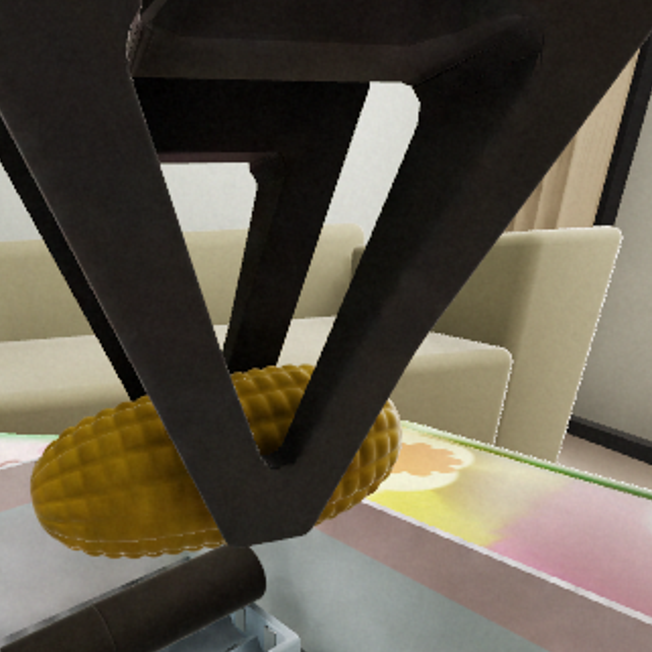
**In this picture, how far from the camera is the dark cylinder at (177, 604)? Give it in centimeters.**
Around 10.1 cm.

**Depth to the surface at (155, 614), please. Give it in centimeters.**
Around 9.6 cm.

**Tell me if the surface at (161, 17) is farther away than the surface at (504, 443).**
Nope.

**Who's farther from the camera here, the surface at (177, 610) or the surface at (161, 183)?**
The surface at (177, 610).

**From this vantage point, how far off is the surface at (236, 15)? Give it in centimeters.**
Around 4.8 cm.

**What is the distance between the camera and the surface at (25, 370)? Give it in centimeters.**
Around 85.8 cm.

